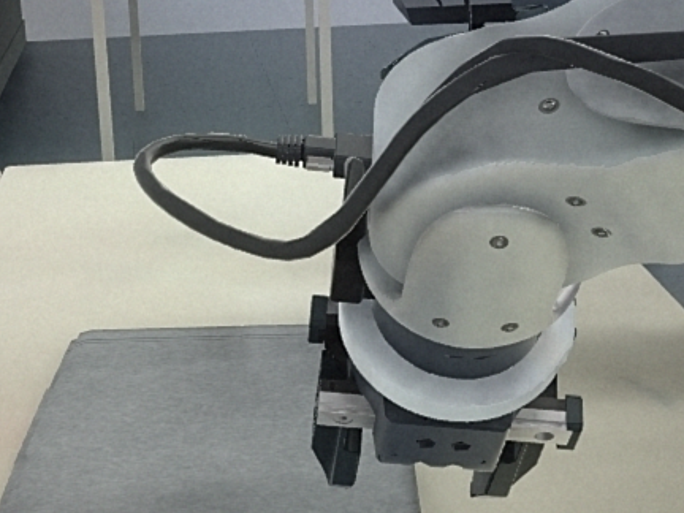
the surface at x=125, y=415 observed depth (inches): 25
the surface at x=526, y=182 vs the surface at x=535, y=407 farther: surface at x=535, y=407
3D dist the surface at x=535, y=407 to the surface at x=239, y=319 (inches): 14
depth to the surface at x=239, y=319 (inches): 30
